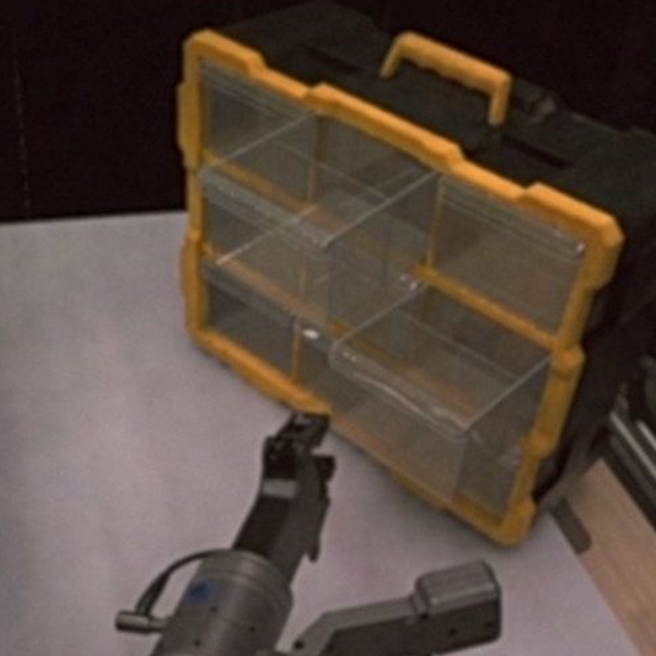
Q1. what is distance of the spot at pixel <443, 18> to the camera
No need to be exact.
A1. Approximately 221 centimeters.

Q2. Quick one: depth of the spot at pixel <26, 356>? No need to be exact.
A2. Approximately 97 centimeters.

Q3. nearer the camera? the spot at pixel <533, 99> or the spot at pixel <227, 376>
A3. The spot at pixel <533, 99>.

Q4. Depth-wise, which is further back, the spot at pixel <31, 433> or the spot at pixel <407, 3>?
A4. The spot at pixel <407, 3>.

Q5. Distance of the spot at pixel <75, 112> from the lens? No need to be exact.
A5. Approximately 207 centimeters.

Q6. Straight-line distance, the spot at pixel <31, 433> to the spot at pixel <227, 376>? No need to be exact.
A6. Approximately 19 centimeters.

